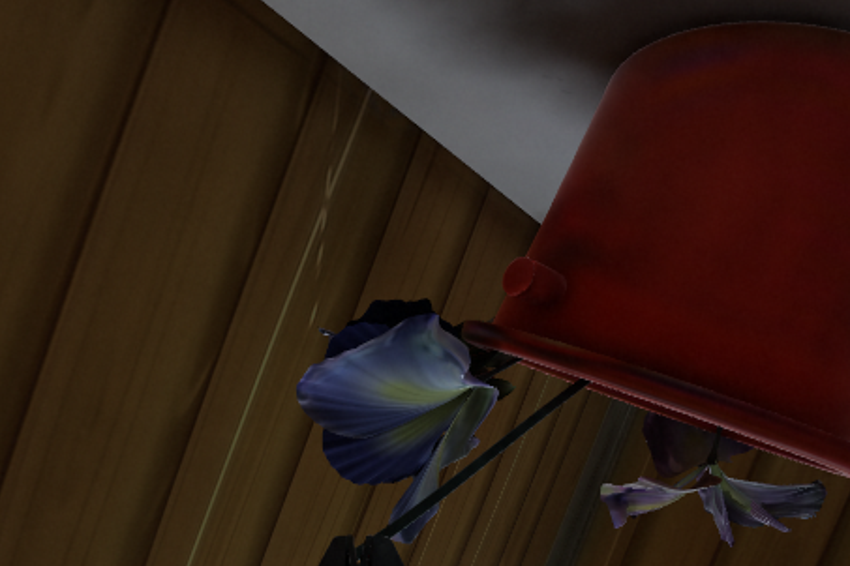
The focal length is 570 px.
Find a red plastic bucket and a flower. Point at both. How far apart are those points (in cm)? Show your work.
Red plastic bucket: pixel (777, 325), depth ~ 21.1 cm
Flower: pixel (456, 484), depth ~ 20.4 cm
Gap across the image ~ 13.2 cm
Depth gap = 21.1 - 20.4 = 0.7 cm
Distance = sqrt(gap across the image**2 + depth gap**2) = sqrt(13.2**2 + 0.7**2) = 13.2 cm
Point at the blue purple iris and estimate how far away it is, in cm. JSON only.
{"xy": [398, 385], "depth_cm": 23.2}
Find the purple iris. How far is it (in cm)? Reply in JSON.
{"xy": [745, 501], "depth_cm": 35.0}
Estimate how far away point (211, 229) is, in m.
0.411
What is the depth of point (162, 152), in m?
0.374
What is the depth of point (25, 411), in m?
0.365
